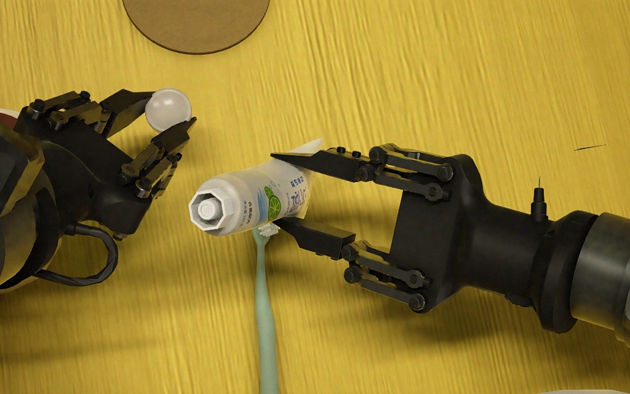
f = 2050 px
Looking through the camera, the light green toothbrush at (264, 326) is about 128 centimeters away.
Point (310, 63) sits 137 centimeters from the camera.
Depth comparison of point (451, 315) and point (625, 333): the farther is point (451, 315).
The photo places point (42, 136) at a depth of 115 centimeters.
